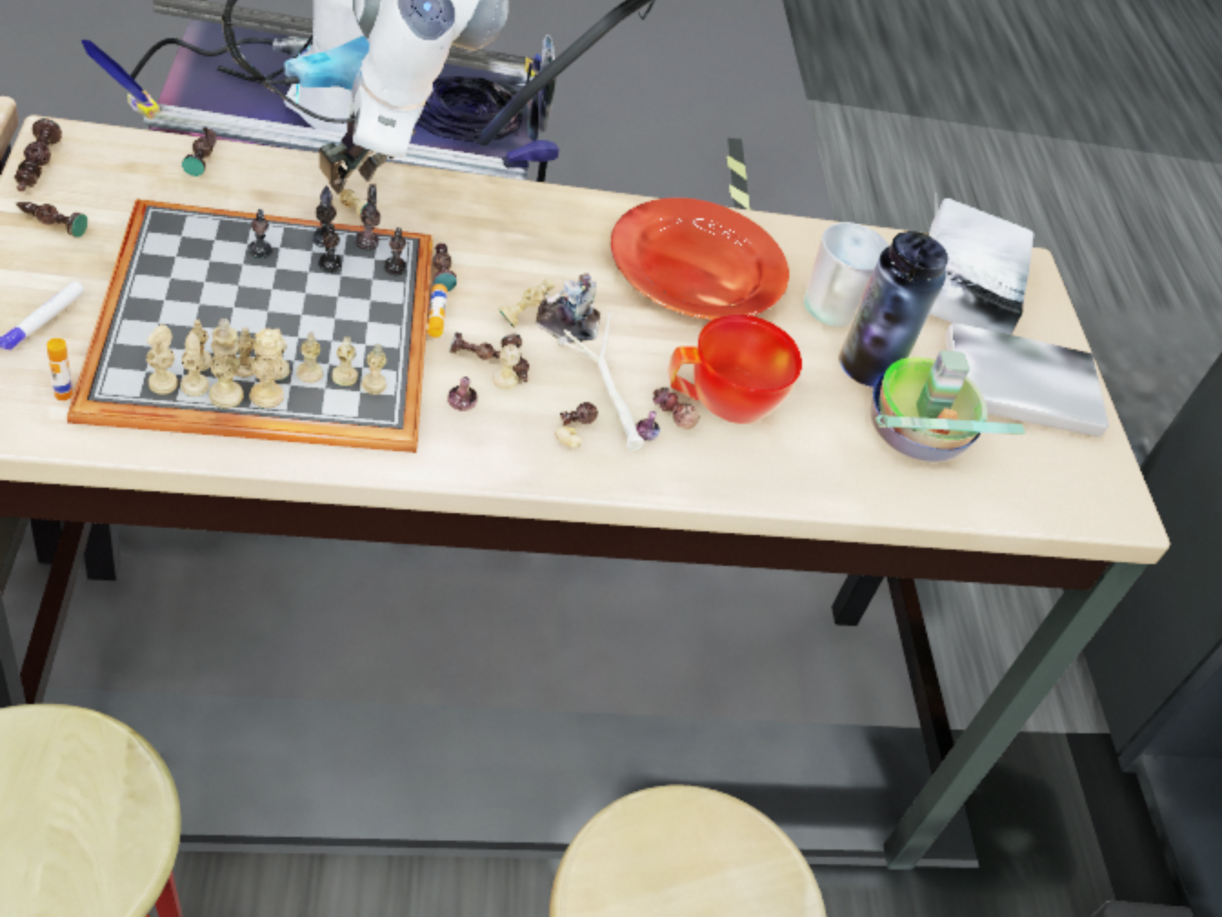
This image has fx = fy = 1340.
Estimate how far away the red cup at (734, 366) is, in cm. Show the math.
Real span ≈ 14.2 cm
Opposite edges: (708, 409), (764, 320)
Apparent span = √((764 − 708)² + (409 − 320)²) = 105 px
Depth = focal length × real span ÷ apparent span = 1340 × 14.2 ÷ 105 = 181.2 cm
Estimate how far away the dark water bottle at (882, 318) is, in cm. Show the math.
Real span ≈ 8.8 cm
Opposite edges: (858, 307), (919, 334)
Apparent span = √((919 − 858)² + (334 − 307)²) = 67 px
Depth = focal length × real span ÷ apparent span = 1340 × 8.8 ÷ 67 = 176.0 cm
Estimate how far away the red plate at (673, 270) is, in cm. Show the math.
Real span ≈ 25.8 cm
Opposite edges: (612, 230), (787, 288)
Apparent span = √((787 − 612)² + (288 − 230)²) = 184 px
Depth = focal length × real span ÷ apparent span = 1340 × 25.8 ÷ 184 = 187.9 cm
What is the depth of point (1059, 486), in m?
1.767
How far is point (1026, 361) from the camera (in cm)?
188.4
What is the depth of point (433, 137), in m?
2.120
